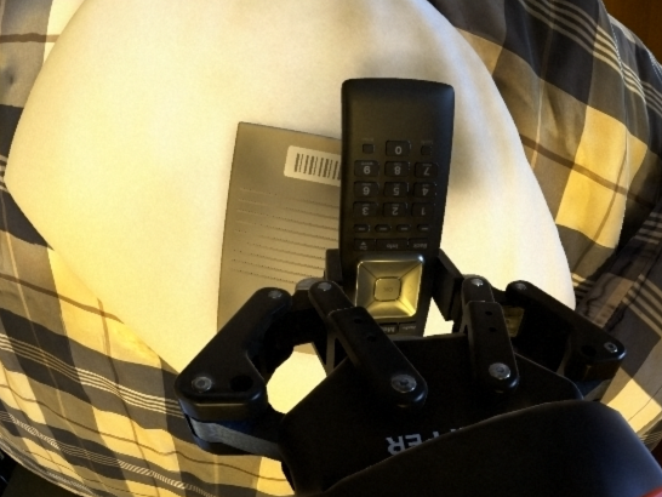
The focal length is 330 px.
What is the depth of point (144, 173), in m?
0.223
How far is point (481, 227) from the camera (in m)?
0.240
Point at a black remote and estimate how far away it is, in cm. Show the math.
Location: (384, 274)
Opposite edges: (339, 206), (444, 208)
Size in pixels = sqrt((444 - 339)^2 + (208 - 206)^2) = 105 px
True size ≈ 4.8 cm
Depth = focal length * true size / size in pixels = 330 * 4.8 / 105 = 15.1 cm
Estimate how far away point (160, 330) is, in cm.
28.1
